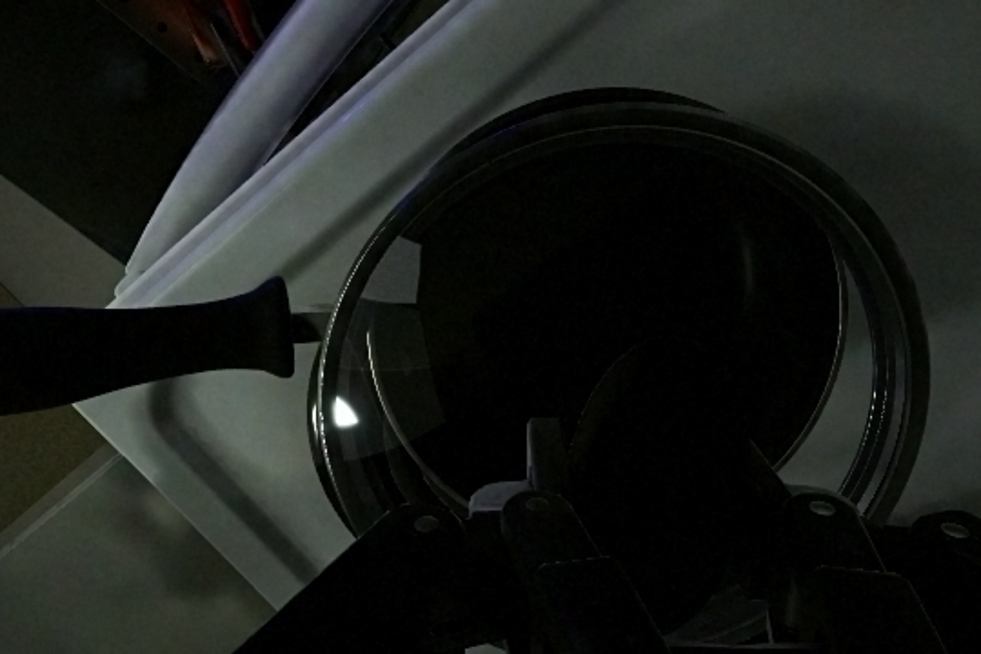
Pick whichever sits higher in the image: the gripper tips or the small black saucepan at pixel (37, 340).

The small black saucepan at pixel (37, 340) is higher in the image.

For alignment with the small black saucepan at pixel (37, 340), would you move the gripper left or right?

My answer: left.

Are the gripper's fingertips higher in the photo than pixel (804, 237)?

No.

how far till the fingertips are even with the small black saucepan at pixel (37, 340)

43 millimetres ahead.

